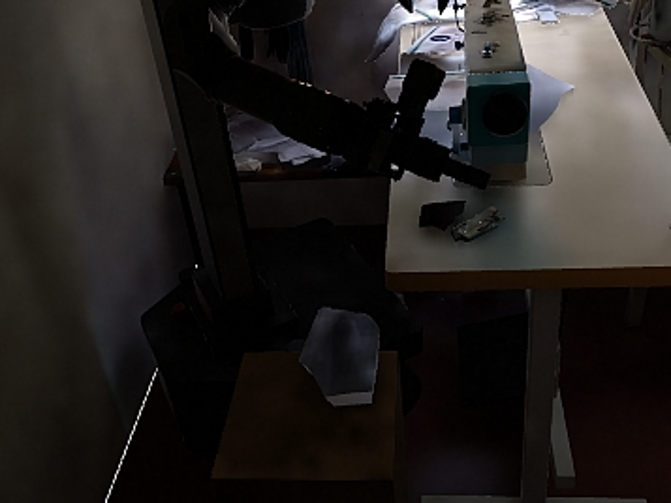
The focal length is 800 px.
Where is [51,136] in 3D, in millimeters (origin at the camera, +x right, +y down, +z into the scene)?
(-609, -248, 1712)

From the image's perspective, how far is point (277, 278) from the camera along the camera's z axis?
2.118m

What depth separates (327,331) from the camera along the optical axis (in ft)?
5.411

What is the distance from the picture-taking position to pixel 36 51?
1.654 meters

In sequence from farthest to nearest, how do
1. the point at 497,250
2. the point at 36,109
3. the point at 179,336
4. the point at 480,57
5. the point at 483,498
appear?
the point at 179,336, the point at 483,498, the point at 36,109, the point at 480,57, the point at 497,250

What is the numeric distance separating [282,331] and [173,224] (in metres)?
0.717

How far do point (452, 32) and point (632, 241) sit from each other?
1.001 meters

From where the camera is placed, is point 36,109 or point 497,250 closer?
point 497,250

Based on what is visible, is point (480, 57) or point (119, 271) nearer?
point (480, 57)

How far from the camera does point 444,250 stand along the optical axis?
1353 mm

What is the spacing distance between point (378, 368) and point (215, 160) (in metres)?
0.550

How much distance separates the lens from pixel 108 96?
2.010 meters

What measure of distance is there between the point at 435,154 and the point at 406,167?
0.047 meters

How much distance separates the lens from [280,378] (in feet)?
5.392

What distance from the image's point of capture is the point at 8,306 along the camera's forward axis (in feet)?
5.018

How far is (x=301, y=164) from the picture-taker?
2.274 metres

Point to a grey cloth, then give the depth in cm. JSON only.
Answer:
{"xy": [348, 342], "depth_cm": 160.6}

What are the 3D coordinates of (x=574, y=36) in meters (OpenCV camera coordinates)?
(0.605, -0.546, 2.032)
